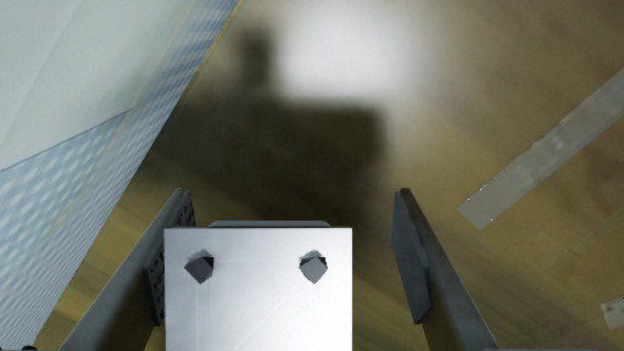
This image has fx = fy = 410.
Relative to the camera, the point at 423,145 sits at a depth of 0.285m.
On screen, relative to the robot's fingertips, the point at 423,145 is higher.
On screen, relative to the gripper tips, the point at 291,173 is higher.
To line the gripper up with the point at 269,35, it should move 0.019m left and 0.056m up.
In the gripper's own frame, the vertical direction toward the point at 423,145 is down.
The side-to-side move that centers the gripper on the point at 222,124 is 0.053m left.
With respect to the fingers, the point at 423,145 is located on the right.
